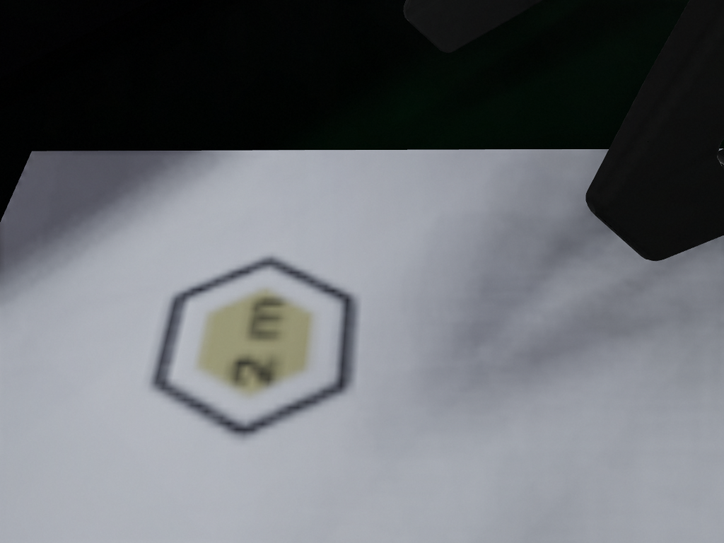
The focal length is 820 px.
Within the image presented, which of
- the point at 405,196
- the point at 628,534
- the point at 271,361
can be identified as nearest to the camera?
the point at 628,534

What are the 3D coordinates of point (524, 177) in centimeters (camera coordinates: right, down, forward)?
(3.6, -2.1, 18.3)

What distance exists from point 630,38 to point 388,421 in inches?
6.87

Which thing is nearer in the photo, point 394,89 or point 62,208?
point 62,208

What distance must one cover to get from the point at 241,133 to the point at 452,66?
7.0 cm

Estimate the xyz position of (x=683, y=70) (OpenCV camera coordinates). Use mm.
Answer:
(36, -23, 92)

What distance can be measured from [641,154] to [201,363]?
3.64 inches

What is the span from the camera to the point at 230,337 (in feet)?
0.524

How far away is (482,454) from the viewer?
141mm

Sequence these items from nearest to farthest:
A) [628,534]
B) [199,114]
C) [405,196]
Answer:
[628,534] < [405,196] < [199,114]

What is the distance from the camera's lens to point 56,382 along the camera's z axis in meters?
0.155

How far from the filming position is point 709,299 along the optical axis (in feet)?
0.524

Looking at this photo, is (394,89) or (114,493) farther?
(394,89)

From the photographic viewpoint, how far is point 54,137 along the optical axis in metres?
0.244

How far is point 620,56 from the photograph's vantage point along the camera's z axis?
0.843ft

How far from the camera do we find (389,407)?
148 mm

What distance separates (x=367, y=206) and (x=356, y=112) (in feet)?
0.241

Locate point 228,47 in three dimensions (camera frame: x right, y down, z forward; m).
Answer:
(-0.044, -0.074, 0.269)

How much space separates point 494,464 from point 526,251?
49mm

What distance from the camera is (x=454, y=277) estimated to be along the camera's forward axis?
16.6 centimetres

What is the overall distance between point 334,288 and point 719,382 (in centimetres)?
7.5

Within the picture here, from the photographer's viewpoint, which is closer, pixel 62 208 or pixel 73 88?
pixel 62 208

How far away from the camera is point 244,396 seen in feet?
0.496
